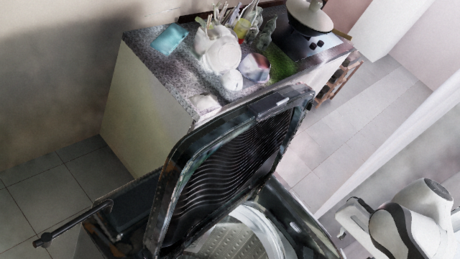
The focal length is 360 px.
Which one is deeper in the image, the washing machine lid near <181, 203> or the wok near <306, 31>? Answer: wok
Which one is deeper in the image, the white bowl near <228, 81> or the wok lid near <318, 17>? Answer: wok lid
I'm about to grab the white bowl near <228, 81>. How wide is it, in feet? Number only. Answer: 0.4
